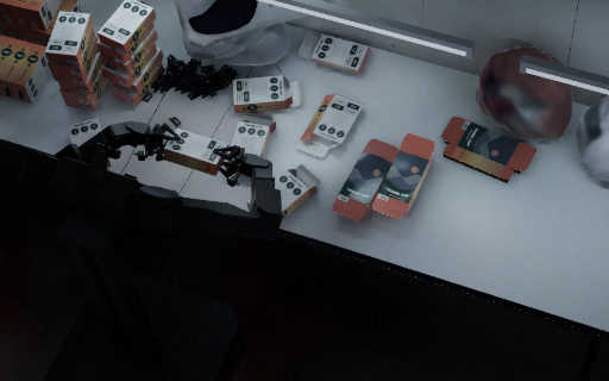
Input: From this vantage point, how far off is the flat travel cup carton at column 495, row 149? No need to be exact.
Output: ~4.5 metres.
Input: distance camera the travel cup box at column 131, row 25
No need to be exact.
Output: ~4.5 metres.
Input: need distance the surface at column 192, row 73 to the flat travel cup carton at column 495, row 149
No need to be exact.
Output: ~1.2 metres.
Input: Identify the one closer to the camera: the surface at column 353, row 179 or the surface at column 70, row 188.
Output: The surface at column 70, row 188.
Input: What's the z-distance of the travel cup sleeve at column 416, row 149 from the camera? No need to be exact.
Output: ~4.4 metres.
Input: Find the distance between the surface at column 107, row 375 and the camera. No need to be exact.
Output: ~4.7 metres.
